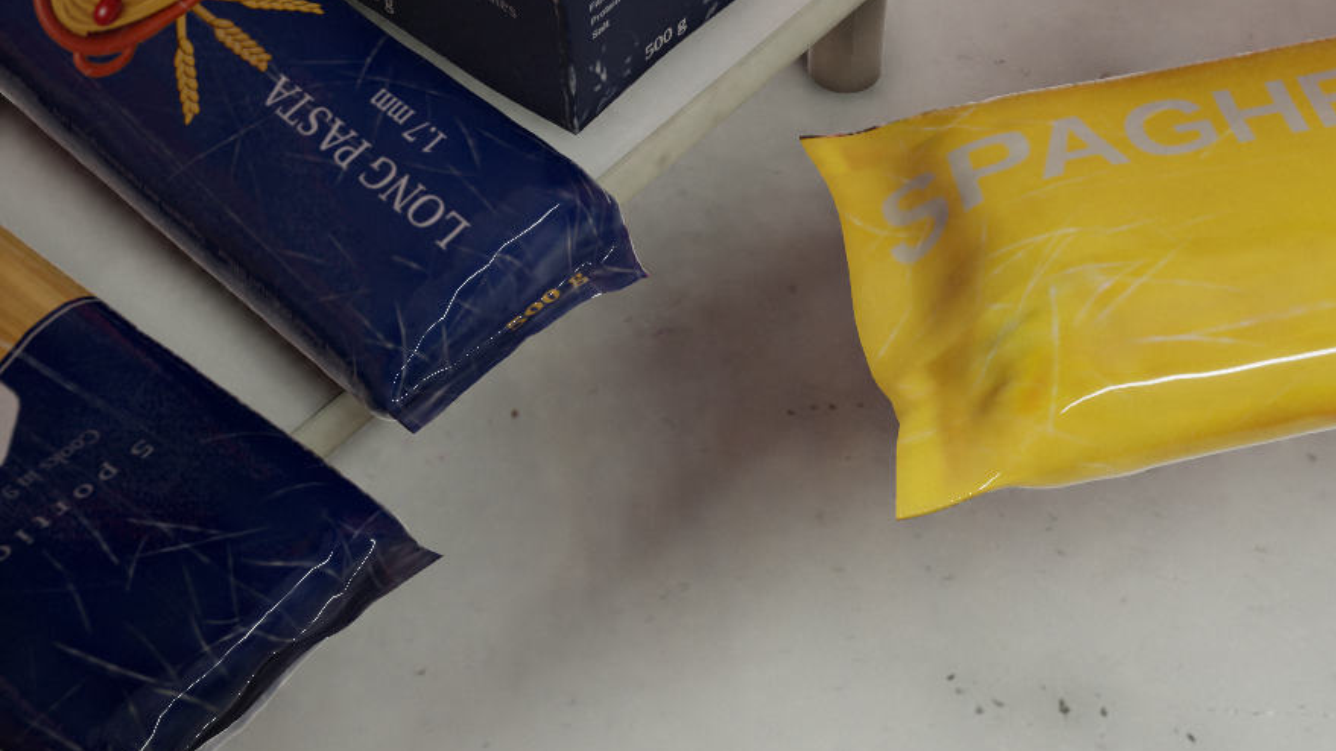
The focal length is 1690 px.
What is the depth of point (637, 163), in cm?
42.5
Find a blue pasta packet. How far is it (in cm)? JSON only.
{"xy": [275, 107], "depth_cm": 37.3}
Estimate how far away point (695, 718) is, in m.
0.406
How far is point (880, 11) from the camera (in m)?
0.501
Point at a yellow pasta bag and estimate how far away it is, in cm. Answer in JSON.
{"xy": [1078, 234], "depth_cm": 29.9}
